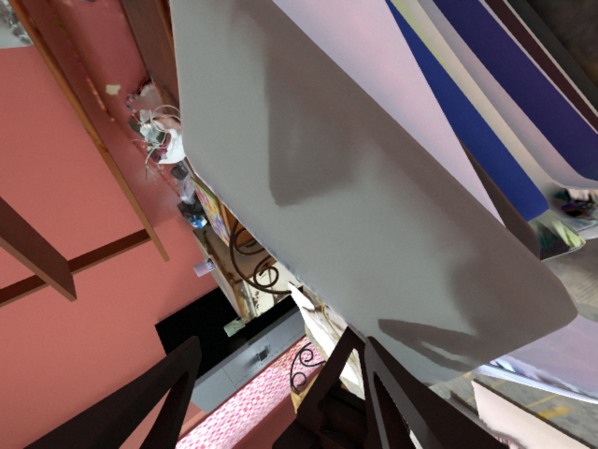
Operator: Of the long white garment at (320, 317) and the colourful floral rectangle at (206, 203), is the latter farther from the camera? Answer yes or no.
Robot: yes
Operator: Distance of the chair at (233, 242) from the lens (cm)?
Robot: 79.6
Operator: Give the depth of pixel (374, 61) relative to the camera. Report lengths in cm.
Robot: 7.6
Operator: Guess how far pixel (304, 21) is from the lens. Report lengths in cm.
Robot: 8.7
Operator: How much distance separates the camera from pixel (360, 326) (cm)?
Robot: 14.9
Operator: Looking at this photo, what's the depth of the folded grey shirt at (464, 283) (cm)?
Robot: 6.2
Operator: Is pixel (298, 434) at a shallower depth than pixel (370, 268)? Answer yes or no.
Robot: no
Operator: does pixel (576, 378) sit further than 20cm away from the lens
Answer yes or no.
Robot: no
